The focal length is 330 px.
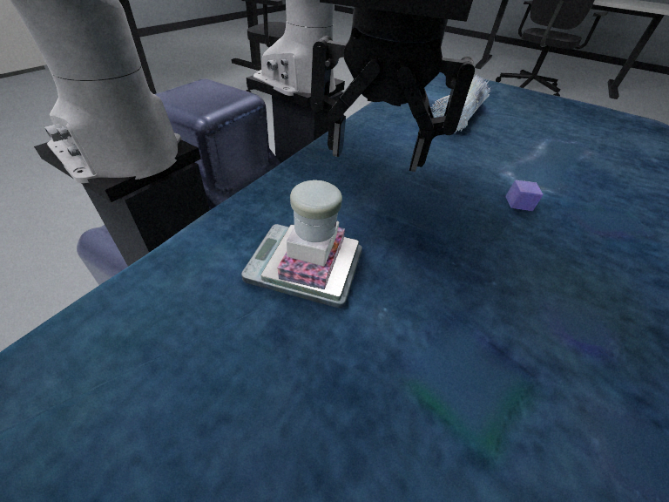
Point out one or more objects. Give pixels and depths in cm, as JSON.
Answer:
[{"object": "white jar", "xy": [315, 228], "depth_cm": 34.7}, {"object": "pink patterned box", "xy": [319, 274], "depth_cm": 36.8}, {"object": "digital scale", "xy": [262, 264], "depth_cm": 40.8}, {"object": "white block", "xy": [301, 247], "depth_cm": 36.5}, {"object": "purple cube", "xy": [520, 194], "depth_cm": 53.1}]

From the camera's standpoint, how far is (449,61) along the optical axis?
0.881 feet

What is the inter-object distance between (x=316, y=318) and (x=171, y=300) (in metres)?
0.169

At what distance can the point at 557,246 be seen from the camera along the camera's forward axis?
0.489 m

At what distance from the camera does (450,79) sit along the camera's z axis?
0.276 metres

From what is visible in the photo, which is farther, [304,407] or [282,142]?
[282,142]

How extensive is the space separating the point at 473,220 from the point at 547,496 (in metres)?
0.357

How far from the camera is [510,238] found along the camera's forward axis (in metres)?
0.494

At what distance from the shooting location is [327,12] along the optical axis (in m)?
0.724

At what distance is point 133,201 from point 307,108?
0.489 meters

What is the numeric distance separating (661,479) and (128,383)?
481mm

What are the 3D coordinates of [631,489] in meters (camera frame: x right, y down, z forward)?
(0.249, 0.200, 0.273)

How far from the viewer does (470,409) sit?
31.1 centimetres

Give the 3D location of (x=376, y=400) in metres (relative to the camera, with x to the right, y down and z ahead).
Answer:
(0.040, 0.143, 0.311)

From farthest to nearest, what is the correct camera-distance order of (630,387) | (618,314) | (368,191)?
(368,191)
(618,314)
(630,387)

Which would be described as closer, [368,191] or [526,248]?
[526,248]

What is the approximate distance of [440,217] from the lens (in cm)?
51.9

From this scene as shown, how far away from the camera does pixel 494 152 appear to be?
0.694 m
